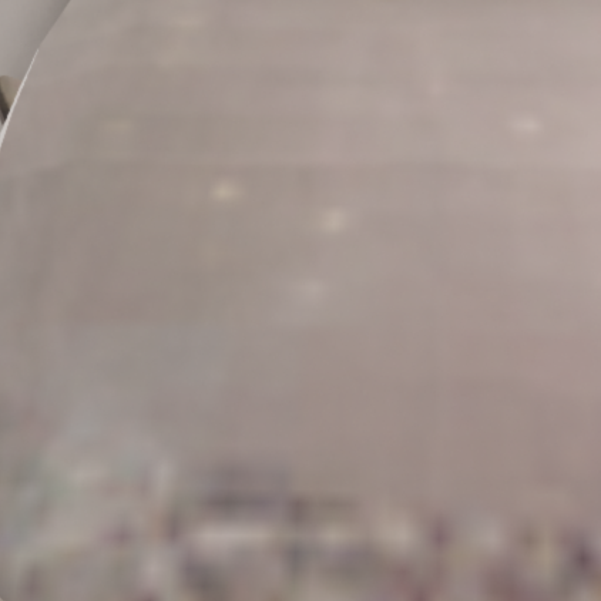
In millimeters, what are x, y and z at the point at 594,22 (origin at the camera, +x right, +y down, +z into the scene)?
(14, -14, 48)

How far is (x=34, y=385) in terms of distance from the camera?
39 mm

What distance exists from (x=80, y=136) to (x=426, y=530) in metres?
0.024

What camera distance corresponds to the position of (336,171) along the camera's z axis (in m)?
0.043

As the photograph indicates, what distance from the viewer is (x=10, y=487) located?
0.038 m

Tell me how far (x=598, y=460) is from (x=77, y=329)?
0.020 metres

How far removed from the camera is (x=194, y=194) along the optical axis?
4.3 centimetres

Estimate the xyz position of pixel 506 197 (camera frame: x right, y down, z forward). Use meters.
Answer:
(0.009, -0.004, 0.042)

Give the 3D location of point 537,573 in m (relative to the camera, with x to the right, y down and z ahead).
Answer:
(0.008, 0.009, 0.034)

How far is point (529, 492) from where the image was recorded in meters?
0.035

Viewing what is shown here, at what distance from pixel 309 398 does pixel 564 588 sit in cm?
1.1

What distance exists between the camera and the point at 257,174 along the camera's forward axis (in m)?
0.044

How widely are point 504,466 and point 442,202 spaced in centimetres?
1.2

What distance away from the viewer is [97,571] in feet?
0.119

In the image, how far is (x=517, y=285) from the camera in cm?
4.0

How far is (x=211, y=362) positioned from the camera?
39 mm
